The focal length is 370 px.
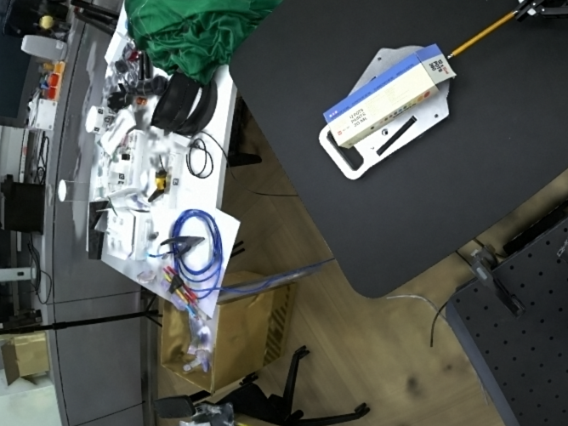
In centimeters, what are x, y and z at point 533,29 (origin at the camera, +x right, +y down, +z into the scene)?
(43.8, -31.7, 48.4)

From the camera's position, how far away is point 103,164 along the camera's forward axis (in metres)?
1.097

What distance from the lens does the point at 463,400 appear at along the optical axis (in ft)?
4.082

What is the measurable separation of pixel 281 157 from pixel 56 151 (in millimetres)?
1431

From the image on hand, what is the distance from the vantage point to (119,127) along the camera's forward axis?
1.153 meters

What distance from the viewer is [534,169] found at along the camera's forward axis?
507 millimetres

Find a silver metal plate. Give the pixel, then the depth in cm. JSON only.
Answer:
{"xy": [434, 116], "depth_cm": 58.7}

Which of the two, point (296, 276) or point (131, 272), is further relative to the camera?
point (296, 276)

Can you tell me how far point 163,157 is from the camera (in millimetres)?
1095

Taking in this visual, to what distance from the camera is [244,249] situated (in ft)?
6.146

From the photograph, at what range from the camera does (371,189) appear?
0.683 meters

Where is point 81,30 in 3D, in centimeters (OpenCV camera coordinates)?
(-107.7, -92.3, 155.5)

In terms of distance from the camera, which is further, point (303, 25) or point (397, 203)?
point (303, 25)

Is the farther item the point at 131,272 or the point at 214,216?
the point at 131,272

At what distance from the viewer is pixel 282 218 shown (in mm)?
1740

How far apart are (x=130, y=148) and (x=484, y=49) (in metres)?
1.075

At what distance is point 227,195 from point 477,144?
4.994 ft

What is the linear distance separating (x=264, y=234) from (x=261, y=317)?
44.6cm
